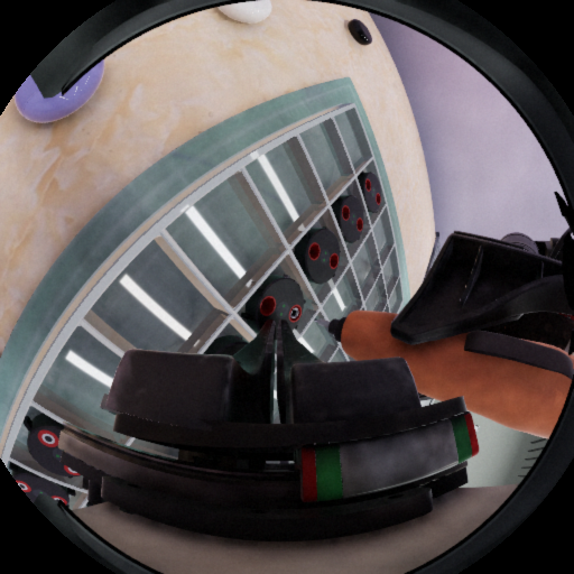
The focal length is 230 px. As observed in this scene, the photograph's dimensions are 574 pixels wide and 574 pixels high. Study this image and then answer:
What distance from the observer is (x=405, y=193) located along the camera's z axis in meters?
0.347

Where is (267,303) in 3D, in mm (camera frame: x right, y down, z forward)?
(-13, 11, 154)

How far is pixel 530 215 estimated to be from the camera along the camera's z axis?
352 mm

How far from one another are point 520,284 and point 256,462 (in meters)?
0.164

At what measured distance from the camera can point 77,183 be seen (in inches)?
2.76

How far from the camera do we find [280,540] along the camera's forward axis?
1.5cm

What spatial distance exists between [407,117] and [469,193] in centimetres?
30.5

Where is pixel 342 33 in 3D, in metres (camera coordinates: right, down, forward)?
(0.075, -0.345, 0.167)

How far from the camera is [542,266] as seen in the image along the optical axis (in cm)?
6.4

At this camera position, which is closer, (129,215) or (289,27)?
(129,215)

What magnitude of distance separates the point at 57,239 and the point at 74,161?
0.127ft

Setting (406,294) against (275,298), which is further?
(406,294)

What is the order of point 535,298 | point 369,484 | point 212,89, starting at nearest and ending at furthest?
1. point 369,484
2. point 535,298
3. point 212,89

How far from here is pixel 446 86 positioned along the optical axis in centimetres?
29.1

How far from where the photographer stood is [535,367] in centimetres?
4.8

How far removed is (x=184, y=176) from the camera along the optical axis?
107 mm

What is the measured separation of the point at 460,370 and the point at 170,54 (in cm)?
22.8
